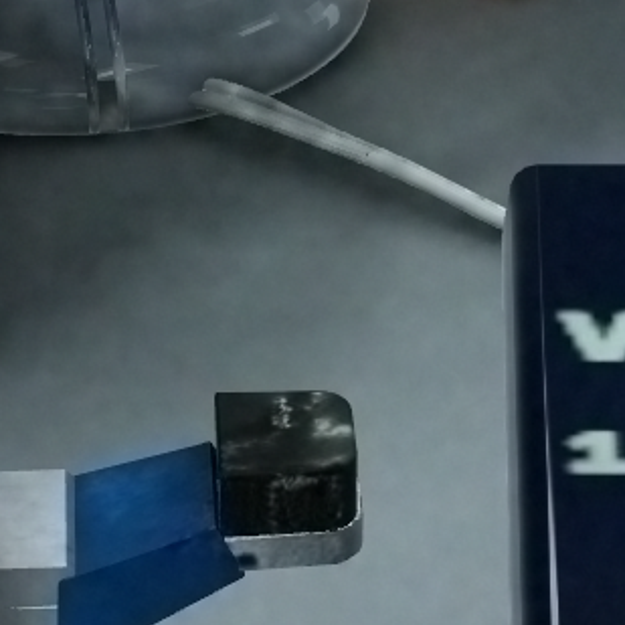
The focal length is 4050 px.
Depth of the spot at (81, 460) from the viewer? Somewhere near 73.9 centimetres.
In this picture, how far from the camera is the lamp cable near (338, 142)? I'd say 82.3 centimetres.
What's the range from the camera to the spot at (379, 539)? I'd say 71.5 centimetres.
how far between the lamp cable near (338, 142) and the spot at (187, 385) approx 8.4 centimetres
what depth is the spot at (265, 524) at The depth is 48.6 centimetres.
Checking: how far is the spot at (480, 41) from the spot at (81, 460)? About 18.3 centimetres.
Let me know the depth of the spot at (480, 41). It's 88.0 centimetres away.
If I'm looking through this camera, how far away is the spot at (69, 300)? The depth is 78.8 centimetres.
